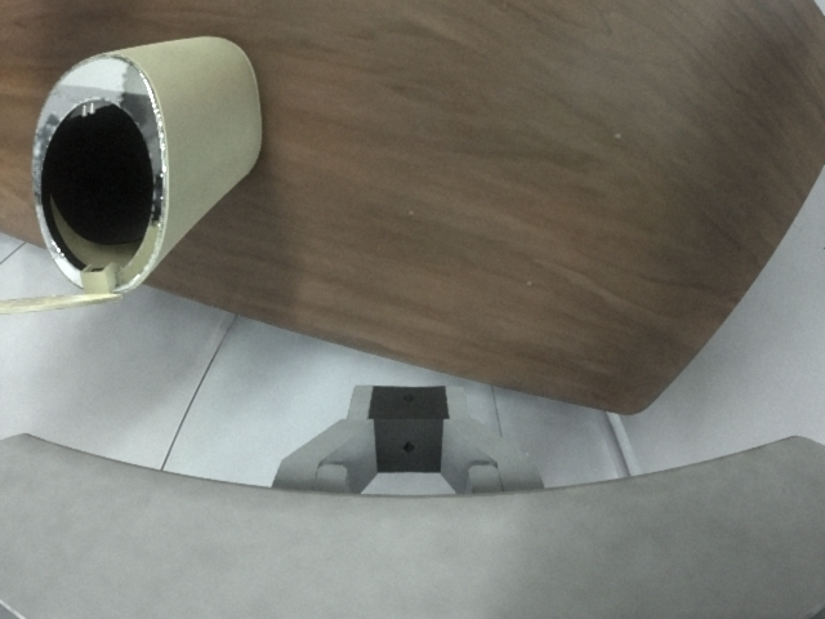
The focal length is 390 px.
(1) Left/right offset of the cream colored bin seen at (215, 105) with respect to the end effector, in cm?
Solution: 12.4 centimeters left
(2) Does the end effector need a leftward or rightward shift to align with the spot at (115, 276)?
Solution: left
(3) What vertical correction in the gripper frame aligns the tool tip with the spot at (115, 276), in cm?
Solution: 1.4 centimeters up
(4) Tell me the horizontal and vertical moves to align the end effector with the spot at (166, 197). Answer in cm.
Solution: 12.9 centimeters left, 5.5 centimeters up
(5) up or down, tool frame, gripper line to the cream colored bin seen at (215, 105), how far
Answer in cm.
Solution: 11.0 centimeters up
